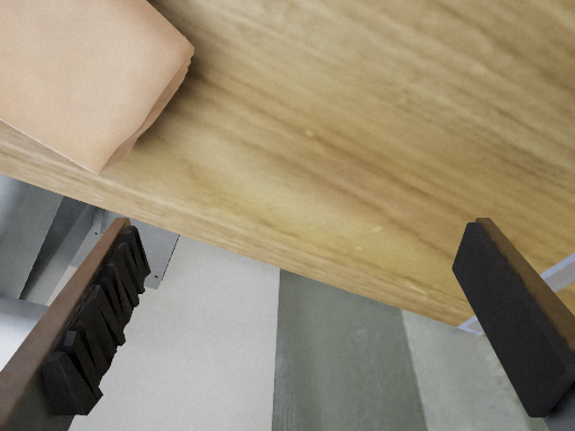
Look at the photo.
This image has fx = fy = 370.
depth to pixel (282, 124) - 15 cm
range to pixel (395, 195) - 17 cm
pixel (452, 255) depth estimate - 20 cm
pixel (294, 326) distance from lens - 107 cm
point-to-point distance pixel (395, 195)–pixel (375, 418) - 59 cm
